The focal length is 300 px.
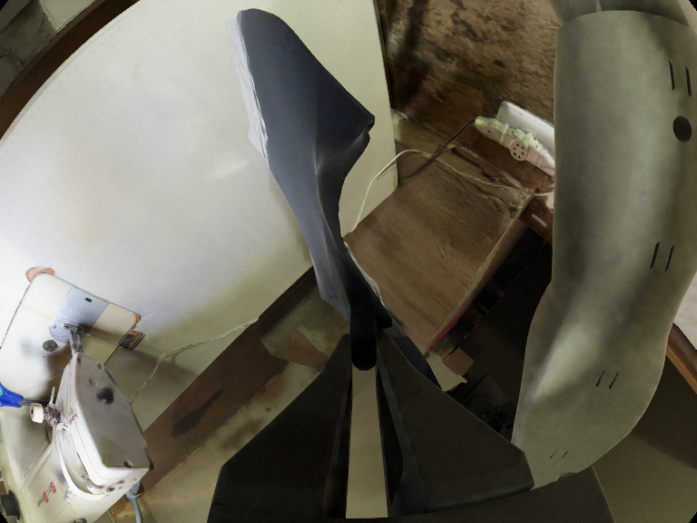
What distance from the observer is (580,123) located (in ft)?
0.30

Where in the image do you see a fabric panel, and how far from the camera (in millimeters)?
(297,149), 100 millimeters

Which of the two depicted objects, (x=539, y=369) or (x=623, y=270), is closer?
(x=623, y=270)

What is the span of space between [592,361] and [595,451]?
85 millimetres

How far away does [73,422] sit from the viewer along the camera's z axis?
170 mm

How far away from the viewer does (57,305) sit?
0.24 meters

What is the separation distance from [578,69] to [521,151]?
0.31 m

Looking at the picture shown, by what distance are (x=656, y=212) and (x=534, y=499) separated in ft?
0.39

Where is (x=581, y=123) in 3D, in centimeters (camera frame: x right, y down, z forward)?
(10.3, -6.1, 9.2)

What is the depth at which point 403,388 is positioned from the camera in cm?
6.4

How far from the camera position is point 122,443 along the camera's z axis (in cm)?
19.5

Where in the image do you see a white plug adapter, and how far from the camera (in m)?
[508,138], 0.359 m

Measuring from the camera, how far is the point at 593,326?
0.364 feet

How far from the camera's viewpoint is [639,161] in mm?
71

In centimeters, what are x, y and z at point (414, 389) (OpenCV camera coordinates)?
(1.5, 3.0, 6.3)

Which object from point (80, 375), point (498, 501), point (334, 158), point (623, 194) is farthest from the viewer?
point (80, 375)

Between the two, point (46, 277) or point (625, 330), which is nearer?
point (625, 330)

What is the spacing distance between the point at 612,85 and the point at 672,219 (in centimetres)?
5.9

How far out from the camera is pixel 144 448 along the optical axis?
217mm
